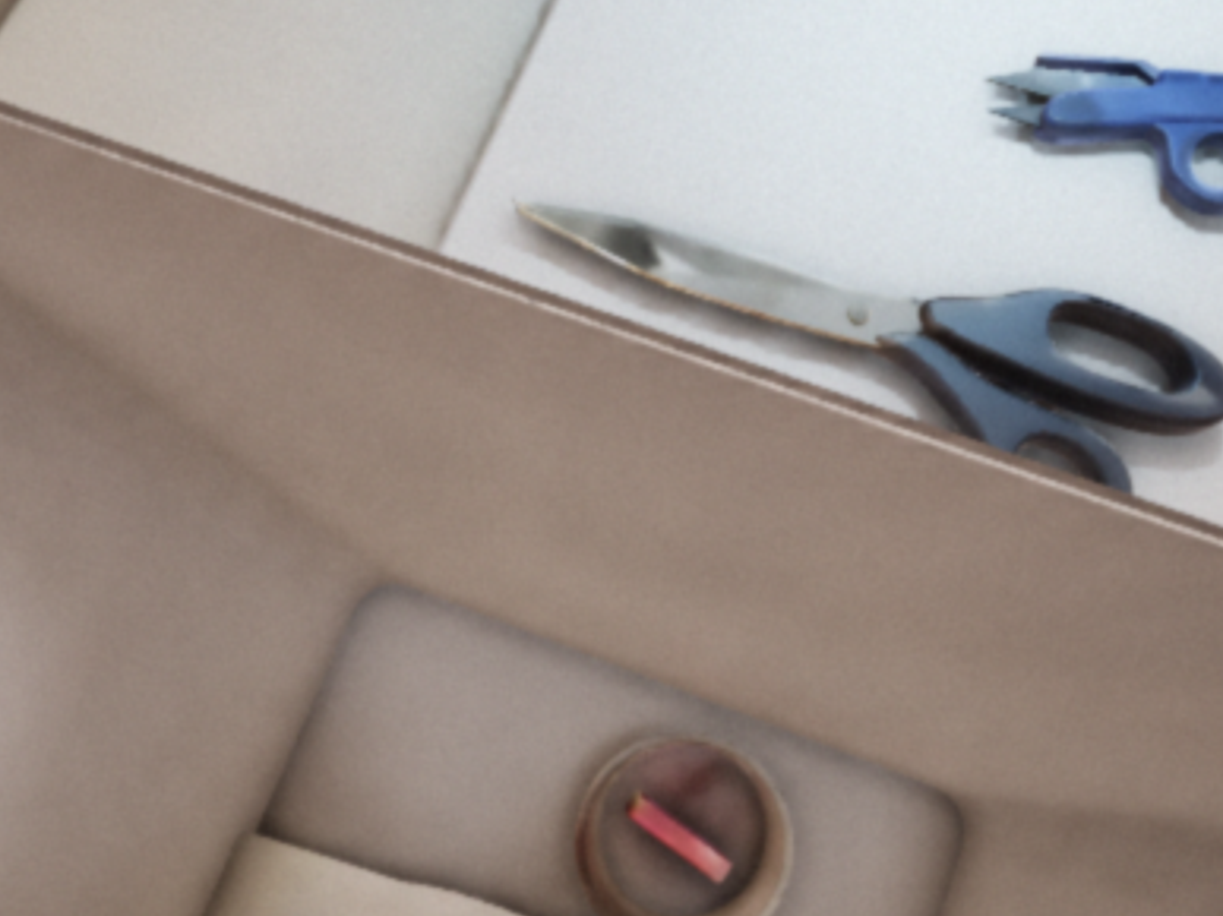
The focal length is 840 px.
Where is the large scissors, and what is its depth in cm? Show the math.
Pixel: (990, 349)
Endpoints: (564, 205), (1210, 428)
Apparent span = √((1210 - 564)² + (428 - 205)²) = 683 px
True span ≈ 22.4 cm
Distance = focal length × true span / apparent span = 840 × 22.4 / 683 = 27.5 cm
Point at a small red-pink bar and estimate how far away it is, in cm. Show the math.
Pixel: (715, 867)
Endpoints: (629, 800), (726, 873)
Apparent span = √((726 - 629)² + (873 - 800)²) = 121 px
True span ≈ 3.6 cm
Distance = focal length × true span / apparent span = 840 × 3.6 / 121 = 25.0 cm
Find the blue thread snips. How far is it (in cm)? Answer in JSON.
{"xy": [1113, 108], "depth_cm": 28.8}
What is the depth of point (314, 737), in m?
0.275
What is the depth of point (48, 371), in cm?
14.5
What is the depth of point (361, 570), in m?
0.266
